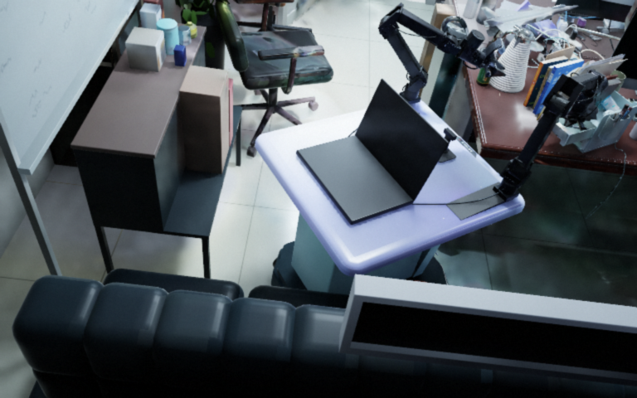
| estimated depth of the open notebook computer at pixel (381,142) | 2.0 metres |
| the grey model airplane at pixel (503,24) vs the carton at pixel (203,98) nearer | the carton |
| depth of the turquoise canister at pixel (166,26) | 2.3 metres |
| farther object (the orange spined book at pixel (529,101) | the spot at (208,279)) | the orange spined book at pixel (529,101) |
| distance from camera to the box at pixel (151,59) | 2.2 metres |
| measured depth of the spot at (279,259) | 2.5 metres |
